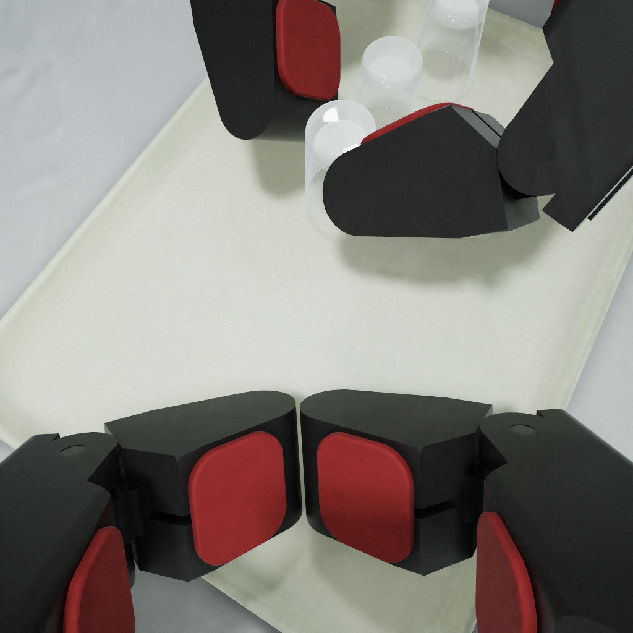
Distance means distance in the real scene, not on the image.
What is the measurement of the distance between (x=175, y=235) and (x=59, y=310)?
5.7cm

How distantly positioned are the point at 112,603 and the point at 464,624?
116 mm

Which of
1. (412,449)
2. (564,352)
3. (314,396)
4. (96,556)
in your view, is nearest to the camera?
(96,556)

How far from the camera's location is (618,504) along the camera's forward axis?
0.099 m

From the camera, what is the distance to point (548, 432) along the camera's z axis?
0.130 m

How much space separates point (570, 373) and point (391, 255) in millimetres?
84

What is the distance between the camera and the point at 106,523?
0.109 metres

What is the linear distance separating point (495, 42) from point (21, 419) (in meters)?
0.280

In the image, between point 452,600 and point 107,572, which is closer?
point 107,572

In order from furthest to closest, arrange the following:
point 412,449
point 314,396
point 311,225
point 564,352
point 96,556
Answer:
point 311,225, point 564,352, point 314,396, point 412,449, point 96,556

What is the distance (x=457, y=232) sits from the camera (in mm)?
139

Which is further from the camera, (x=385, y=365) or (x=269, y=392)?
(x=385, y=365)

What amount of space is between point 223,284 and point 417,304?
0.270ft

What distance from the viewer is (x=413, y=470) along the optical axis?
131 mm

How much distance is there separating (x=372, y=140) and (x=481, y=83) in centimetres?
14.2

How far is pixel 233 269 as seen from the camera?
0.723ft

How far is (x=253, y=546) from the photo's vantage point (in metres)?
0.149

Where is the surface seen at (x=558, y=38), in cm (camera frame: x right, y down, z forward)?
(5.4, -6.2, 11.5)

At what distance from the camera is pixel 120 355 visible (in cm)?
20.8

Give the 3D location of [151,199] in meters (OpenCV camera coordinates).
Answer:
(-0.075, -0.053, 0.233)

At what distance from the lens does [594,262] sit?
220mm

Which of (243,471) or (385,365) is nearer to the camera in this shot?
(243,471)

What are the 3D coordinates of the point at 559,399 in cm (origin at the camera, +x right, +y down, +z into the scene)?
(9.0, 3.1, 19.1)
